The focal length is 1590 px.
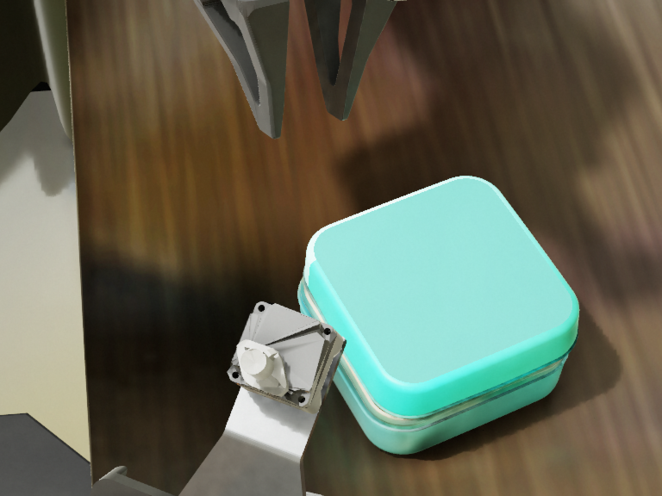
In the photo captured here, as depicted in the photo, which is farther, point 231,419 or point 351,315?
point 351,315

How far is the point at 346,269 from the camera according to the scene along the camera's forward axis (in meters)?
0.689

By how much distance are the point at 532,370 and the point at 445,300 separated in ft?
0.155

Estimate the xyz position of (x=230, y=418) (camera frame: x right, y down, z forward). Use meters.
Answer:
(-0.030, 0.051, 0.477)

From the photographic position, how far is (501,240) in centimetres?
69.8

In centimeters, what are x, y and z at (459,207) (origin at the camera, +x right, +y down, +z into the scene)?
(5.8, -1.8, 71.0)

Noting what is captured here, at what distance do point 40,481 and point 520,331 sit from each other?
26.55 inches

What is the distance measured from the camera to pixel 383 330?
0.668 meters

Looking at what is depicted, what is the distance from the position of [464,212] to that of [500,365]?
80 millimetres

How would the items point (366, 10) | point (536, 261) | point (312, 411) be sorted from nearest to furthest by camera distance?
point (312, 411) → point (366, 10) → point (536, 261)

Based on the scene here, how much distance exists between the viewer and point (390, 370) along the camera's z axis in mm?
656

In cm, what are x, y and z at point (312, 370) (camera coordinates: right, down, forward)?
(-0.5, 3.5, 45.6)

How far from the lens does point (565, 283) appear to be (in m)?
0.684

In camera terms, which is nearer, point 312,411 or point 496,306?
point 312,411

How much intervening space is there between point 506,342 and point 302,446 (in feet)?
0.692

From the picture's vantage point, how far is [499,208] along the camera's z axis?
0.710m

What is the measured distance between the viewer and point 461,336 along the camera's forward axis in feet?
2.187

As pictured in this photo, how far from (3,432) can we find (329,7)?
0.695 meters

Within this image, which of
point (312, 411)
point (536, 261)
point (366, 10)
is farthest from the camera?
point (536, 261)

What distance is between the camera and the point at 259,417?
47.6 cm

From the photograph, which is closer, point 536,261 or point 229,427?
point 229,427

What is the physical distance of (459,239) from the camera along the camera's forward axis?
0.699m

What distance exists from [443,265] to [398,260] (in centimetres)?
2.0
